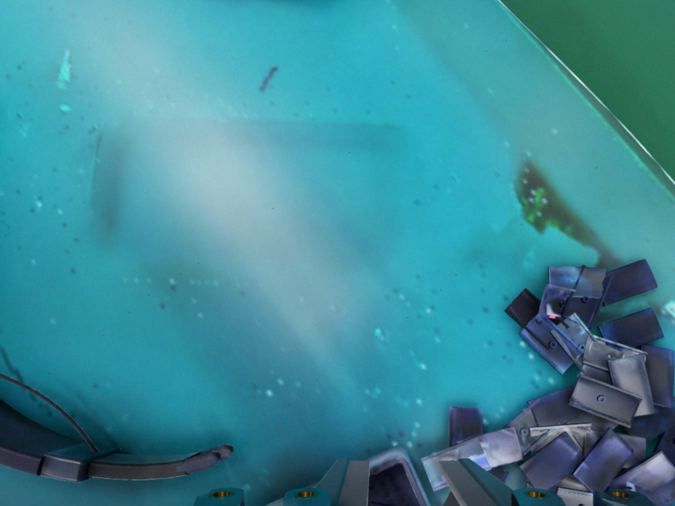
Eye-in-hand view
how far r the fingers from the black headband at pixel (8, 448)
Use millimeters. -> The gap is 162 millimeters.
